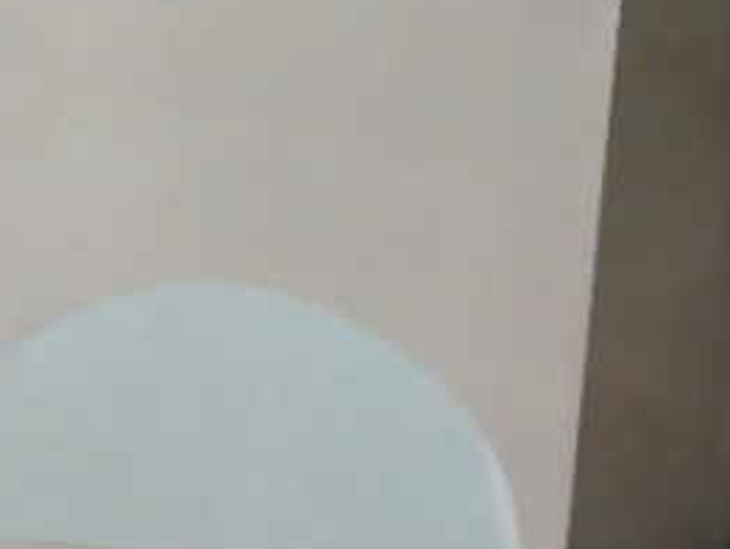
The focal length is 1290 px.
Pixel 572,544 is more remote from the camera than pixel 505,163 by 85.4 centimetres.
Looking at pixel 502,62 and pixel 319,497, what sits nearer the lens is pixel 319,497.
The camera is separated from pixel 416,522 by 13.6 centimetres.
